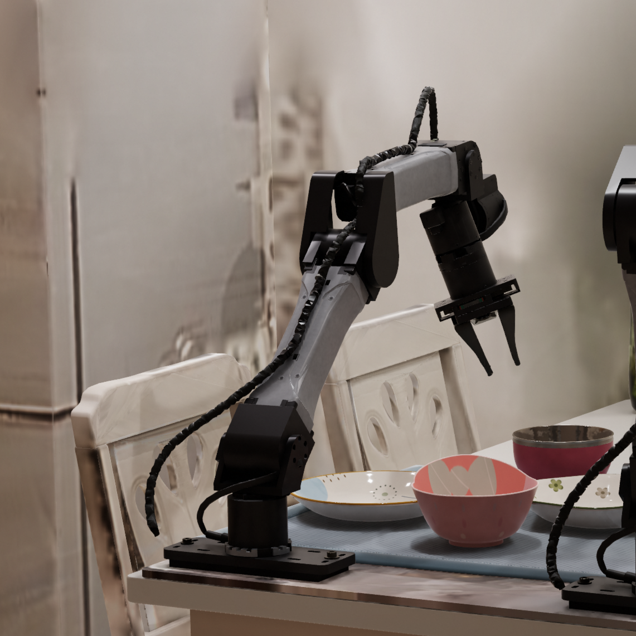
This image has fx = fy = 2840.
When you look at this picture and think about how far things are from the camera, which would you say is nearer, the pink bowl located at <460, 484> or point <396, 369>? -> pink bowl located at <460, 484>
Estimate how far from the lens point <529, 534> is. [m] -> 3.08
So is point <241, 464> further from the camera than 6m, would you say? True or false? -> False.
